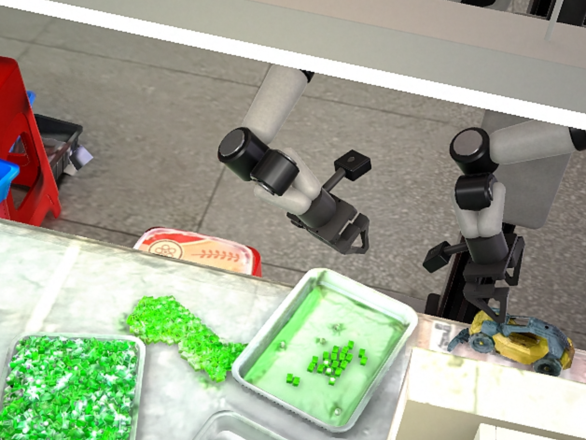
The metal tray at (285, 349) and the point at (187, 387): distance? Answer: 0.18 m
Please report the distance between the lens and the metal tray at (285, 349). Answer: 1.44 m
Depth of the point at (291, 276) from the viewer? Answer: 2.61 m
